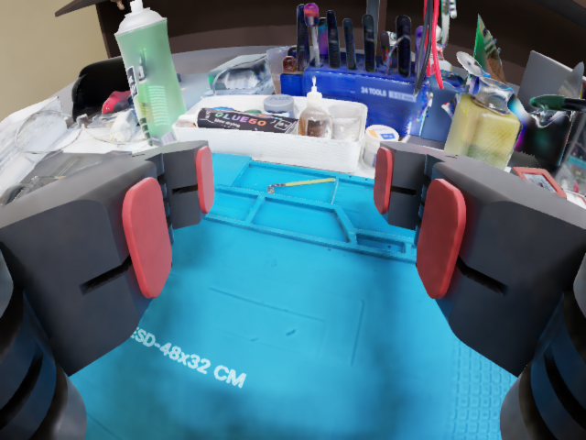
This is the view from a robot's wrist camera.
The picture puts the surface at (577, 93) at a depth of 0.184 m.
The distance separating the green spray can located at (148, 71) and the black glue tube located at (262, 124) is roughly 0.154 m.
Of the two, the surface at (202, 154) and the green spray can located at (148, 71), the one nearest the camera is the surface at (202, 154).
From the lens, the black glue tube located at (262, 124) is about 0.276 m away.
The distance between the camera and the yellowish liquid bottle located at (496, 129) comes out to 0.200 m.
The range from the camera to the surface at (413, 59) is 0.381 m.
